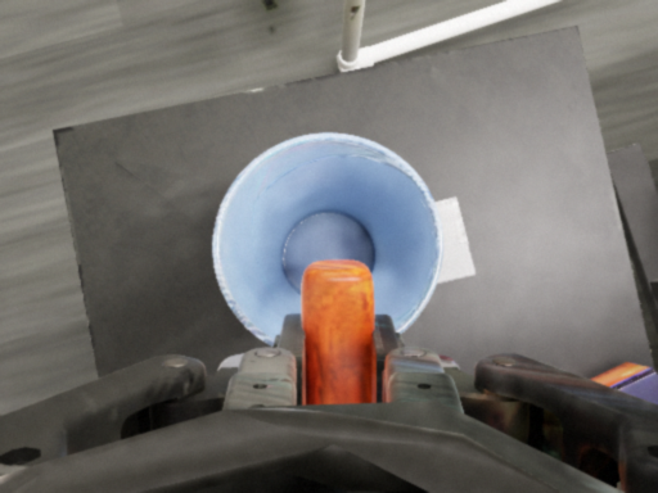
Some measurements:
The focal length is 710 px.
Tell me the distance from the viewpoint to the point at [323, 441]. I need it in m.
About 0.048 meters
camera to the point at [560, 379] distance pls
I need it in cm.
About 13.7 centimeters
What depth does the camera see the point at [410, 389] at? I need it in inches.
About 4.8 inches
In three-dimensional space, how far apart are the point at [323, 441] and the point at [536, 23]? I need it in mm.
About 1502 millimeters
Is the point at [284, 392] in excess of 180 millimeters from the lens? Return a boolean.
False
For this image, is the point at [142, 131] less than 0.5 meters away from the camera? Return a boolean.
True
